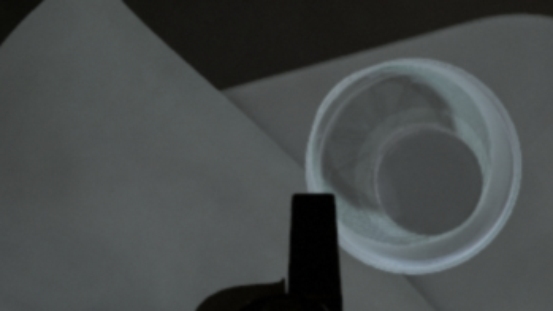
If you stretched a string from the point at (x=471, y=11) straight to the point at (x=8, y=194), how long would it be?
~85.3 cm.
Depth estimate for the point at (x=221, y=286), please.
~41.0 cm.
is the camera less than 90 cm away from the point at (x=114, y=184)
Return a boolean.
True
